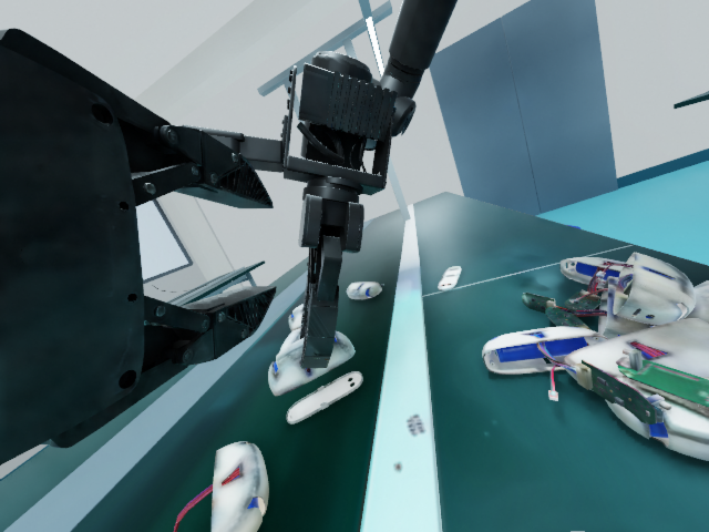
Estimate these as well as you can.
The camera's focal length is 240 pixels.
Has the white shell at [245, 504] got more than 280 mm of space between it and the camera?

No

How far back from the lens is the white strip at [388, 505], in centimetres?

16.8

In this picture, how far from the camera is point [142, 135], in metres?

0.092

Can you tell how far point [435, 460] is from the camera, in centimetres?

18.4

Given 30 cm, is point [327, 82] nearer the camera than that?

Yes

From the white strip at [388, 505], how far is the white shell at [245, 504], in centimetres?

10.7

